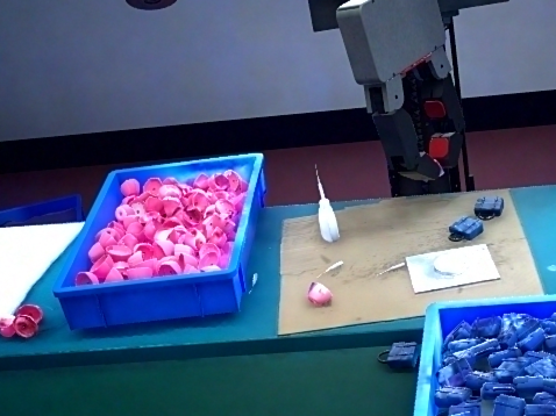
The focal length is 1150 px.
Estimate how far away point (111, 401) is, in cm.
153.5
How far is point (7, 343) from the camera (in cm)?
165.3
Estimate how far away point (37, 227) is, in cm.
195.6
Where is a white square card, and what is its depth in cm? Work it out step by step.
Position in the image: (418, 264)
Edges: (410, 275), (493, 261)
Apparent size = sqrt((493 - 410)^2 + (275 - 261)^2) = 84 px
Physical size ≈ 12.0 cm
Depth = focal length * physical size / apparent size = 1150 * 12.0 / 84 = 164.3 cm
